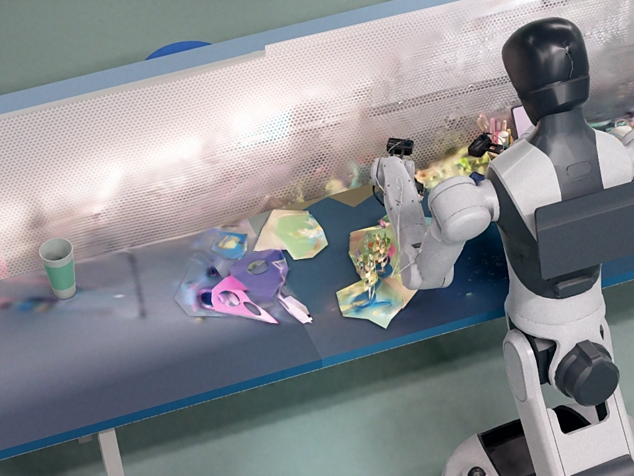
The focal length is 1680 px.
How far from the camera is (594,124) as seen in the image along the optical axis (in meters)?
4.759

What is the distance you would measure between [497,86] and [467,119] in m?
0.123

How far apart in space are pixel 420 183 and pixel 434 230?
0.552 metres

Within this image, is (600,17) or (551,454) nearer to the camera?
(551,454)

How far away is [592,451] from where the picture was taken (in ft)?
13.477

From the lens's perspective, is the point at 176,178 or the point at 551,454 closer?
the point at 551,454

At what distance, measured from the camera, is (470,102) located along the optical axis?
4.557 m

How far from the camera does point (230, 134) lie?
4.359 m

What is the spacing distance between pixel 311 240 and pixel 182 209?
35.3 cm

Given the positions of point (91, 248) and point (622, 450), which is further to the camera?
point (91, 248)

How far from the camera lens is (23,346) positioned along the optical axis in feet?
13.953

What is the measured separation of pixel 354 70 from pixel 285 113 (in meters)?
0.211

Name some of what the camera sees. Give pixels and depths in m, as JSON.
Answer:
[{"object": "pink paper sheet", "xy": [218, 307], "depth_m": 4.308}, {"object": "paper cup", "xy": [64, 287], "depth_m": 4.335}, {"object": "translucent sheet", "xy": [205, 279], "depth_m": 4.389}, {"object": "blue paper sheet", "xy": [225, 242], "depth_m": 4.487}, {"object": "purple paper sheet", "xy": [262, 290], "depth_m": 4.347}]

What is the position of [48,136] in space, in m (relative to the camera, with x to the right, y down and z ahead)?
(-0.666, -0.251, 4.175)

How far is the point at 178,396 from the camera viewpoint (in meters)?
4.101

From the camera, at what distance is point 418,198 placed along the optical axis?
4147 millimetres

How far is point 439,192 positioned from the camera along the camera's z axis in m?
3.779

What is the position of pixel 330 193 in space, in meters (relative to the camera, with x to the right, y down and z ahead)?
(0.036, -0.121, 4.600)
